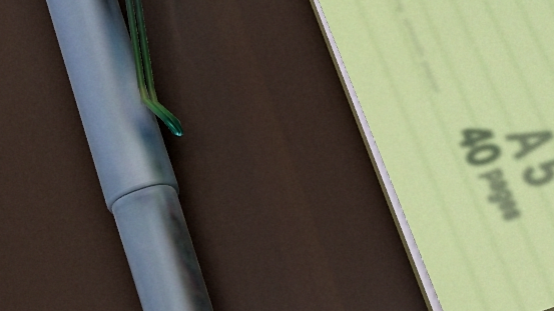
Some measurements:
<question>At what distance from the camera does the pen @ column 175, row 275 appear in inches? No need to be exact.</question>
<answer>7 inches from the camera.</answer>
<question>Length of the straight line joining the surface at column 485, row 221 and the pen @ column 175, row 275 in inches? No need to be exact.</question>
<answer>approx 2 inches</answer>
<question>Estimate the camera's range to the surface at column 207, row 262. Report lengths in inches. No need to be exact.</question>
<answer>Depth: 8 inches.</answer>
